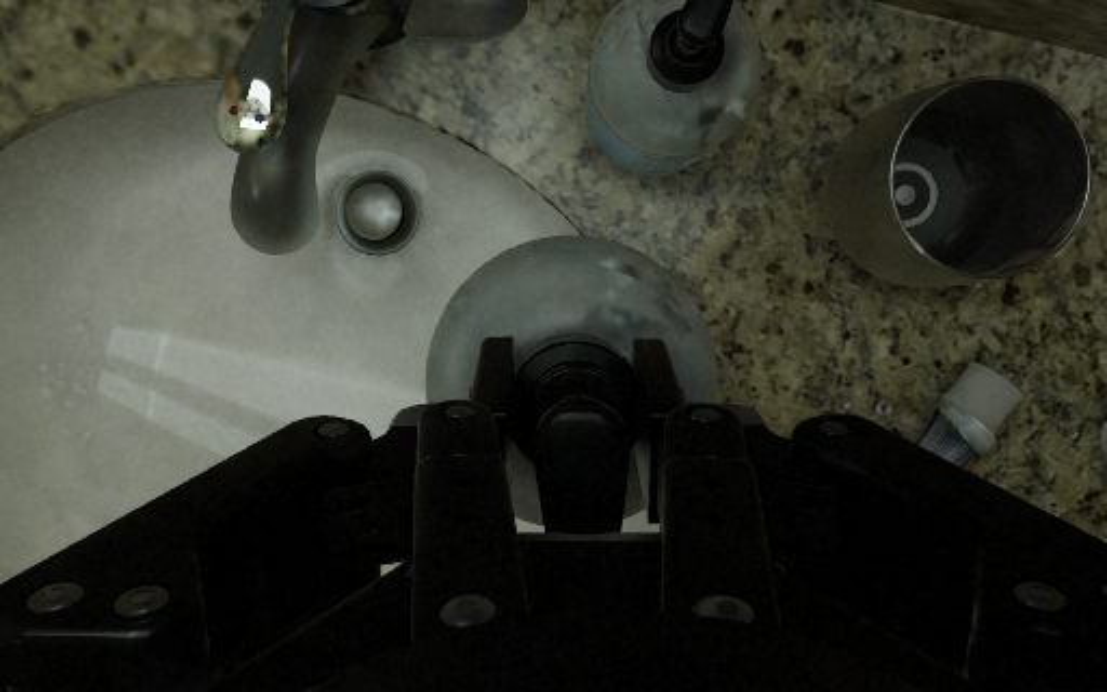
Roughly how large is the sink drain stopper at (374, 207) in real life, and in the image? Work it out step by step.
True size ≈ 3.6 cm
Edges: (374, 184), (374, 240)
Size in pixels = 240 - 184 = 56 px
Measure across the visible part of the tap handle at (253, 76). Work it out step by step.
True size ≈ 5.1 cm
Edges: (246, 153), (259, 17)
Size in pixels = √((259 - 246)² + (153 - 17)²) = 137 px
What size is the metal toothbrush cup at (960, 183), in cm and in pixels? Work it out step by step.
True size ≈ 10.9 cm
Edges: (826, 210), (1091, 157)
Size in pixels = √((1091 - 826)² + (210 - 157)²) = 270 px
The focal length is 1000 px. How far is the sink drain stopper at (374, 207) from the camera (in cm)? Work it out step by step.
Distance = focal length · true size / size in pixels = 1000 · 3.6 / 56 = 64.3 cm
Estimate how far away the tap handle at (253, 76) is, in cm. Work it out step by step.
Distance = focal length · true size / size in pixels = 1000 · 5.1 / 137 = 37.2 cm
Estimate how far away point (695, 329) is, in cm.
21.4
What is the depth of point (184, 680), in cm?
11.0
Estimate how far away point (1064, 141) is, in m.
0.400
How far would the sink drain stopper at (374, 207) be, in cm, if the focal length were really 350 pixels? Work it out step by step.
Distance = focal length · true size / size in pixels = 350 · 3.6 / 56 = 22.5 cm
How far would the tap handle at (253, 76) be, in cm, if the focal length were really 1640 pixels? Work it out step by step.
Distance = focal length · true size / size in pixels = 1640 · 5.1 / 137 = 61.1 cm
